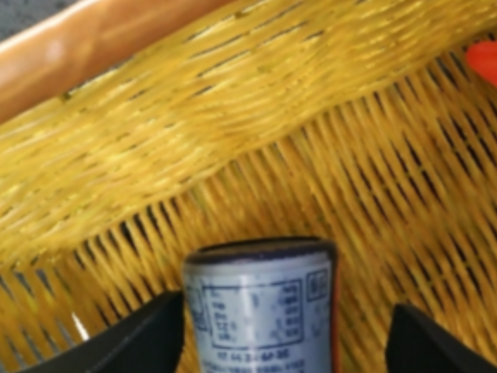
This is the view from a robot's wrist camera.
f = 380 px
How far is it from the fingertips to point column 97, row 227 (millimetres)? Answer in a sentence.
The gap between the jaw tips and point column 97, row 227 is about 73 mm.
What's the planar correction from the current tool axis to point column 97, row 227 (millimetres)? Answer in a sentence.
The alignment correction needed for point column 97, row 227 in the gripper's own frame is 67 mm left and 24 mm up.
